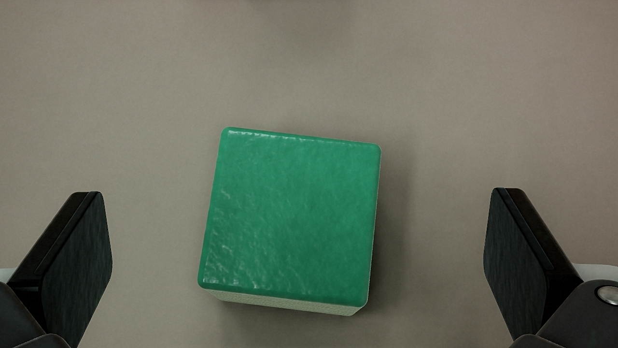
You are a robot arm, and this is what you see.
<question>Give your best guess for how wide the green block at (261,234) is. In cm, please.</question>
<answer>4.8 cm</answer>
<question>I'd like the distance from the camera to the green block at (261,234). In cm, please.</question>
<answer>18.9 cm</answer>
